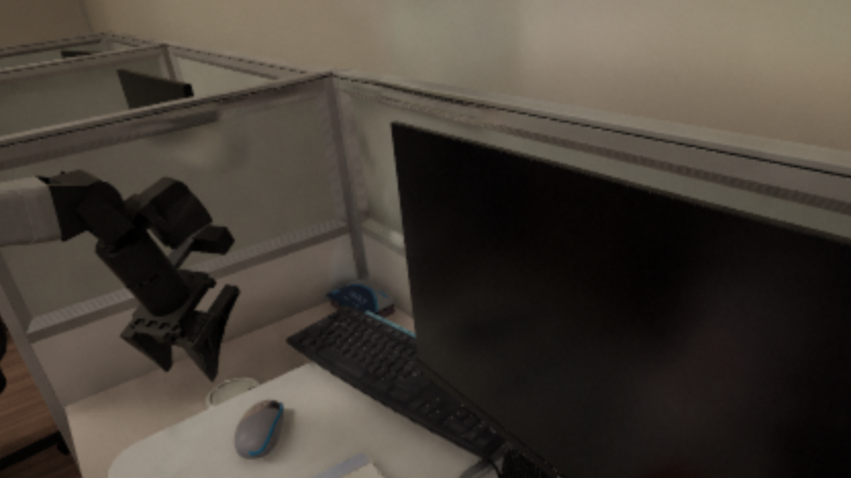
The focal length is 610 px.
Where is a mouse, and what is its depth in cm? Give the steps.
Position in the image: (249, 436)
Edge pixels: (245, 459), (274, 400)
Size in pixels = √((274 − 245)² + (459 − 400)²) = 66 px
Physical size ≈ 9.4 cm
Depth = focal length × physical size / size in pixels = 610 × 9.4 / 66 = 86.9 cm
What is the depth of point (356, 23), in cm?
111.6
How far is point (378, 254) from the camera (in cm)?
121.8
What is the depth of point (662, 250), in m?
0.41
